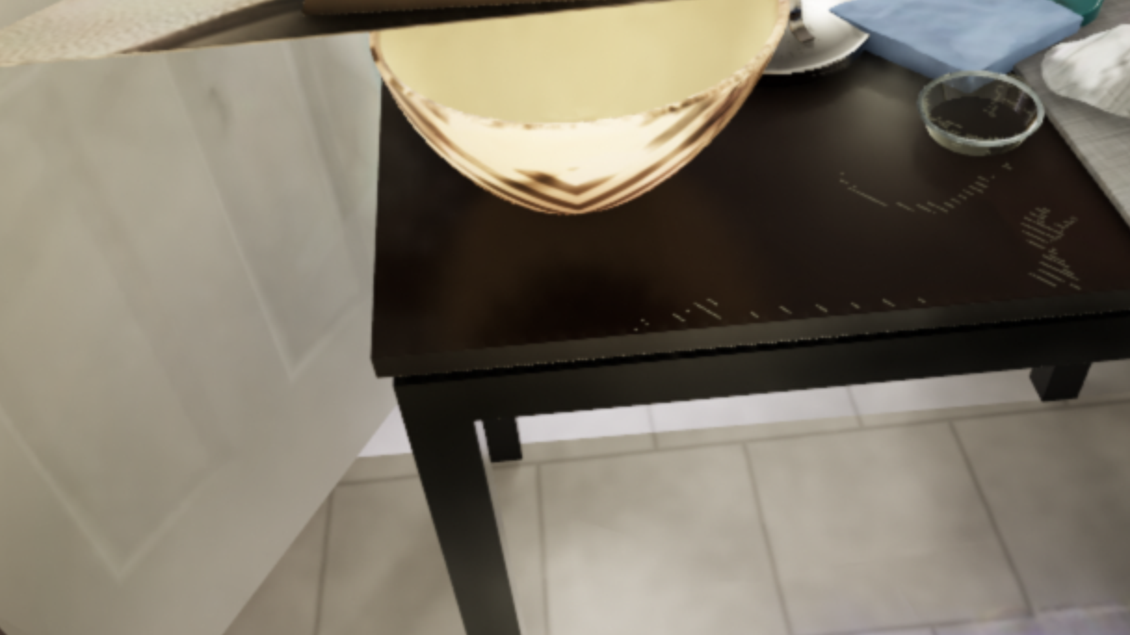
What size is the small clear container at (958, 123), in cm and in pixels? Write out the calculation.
Physical size ≈ 9.5 cm
Edge pixels: (918, 113), (1044, 113)
Size in the image = 1044 − 918 = 126 px
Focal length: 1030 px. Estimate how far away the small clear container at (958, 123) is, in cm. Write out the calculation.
Distance from the camera = focal length × physical size / size in the image = 1030 × 9.5 / 126 = 77.7 cm
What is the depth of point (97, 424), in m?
1.064
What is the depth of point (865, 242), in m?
0.763
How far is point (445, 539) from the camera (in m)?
0.879
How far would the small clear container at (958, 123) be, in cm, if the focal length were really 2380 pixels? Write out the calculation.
Distance from the camera = focal length × physical size / size in the image = 2380 × 9.5 / 126 = 179.4 cm
